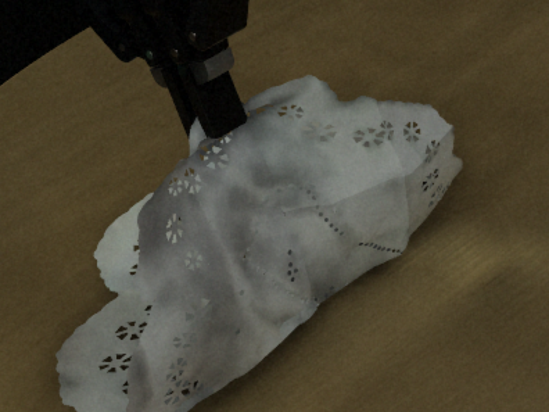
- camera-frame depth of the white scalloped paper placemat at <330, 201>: 1086 millimeters.
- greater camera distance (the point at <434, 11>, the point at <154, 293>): The point at <434, 11>.
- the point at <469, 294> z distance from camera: 1124 millimeters.
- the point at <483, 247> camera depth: 1142 millimeters.
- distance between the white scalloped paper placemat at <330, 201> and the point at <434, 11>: 198 millimeters.
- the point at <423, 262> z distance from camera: 1136 millimeters.
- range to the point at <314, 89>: 1070 millimeters.
